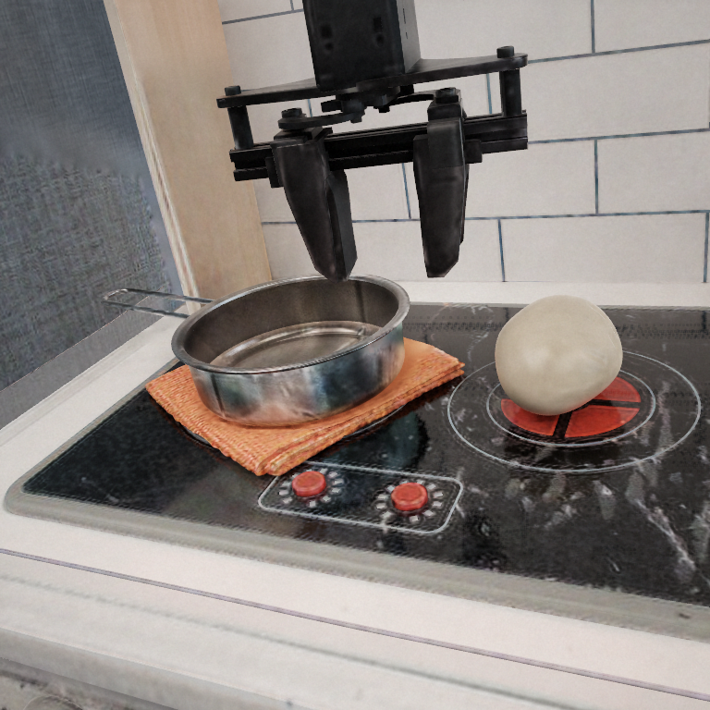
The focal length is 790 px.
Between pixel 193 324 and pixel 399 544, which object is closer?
pixel 399 544

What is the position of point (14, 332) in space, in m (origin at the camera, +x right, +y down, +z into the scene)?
(-0.200, -0.013, 0.462)

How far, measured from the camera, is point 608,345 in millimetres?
272

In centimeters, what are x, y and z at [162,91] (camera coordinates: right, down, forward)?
(-9.4, -12.8, 38.4)

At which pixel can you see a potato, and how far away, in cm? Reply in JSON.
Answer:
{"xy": [557, 364], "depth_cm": 26.3}

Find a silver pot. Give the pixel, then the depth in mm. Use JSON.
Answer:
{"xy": [246, 361], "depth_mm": 361}

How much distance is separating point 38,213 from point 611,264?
13.08 inches

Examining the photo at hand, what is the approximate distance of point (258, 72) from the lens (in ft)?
1.40

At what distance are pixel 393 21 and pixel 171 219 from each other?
0.20m

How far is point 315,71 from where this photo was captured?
0.808 feet

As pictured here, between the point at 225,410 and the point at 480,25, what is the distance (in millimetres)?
218

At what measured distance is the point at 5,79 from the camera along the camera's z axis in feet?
1.47

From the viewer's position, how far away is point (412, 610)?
0.22 m

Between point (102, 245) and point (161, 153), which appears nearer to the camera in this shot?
point (161, 153)

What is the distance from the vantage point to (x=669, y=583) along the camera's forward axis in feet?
0.67

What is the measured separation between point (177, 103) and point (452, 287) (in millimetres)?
172

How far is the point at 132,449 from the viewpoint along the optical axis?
0.31 m

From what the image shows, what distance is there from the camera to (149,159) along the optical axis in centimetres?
39.2

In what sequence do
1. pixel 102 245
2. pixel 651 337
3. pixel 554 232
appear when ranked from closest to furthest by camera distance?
pixel 651 337 < pixel 554 232 < pixel 102 245
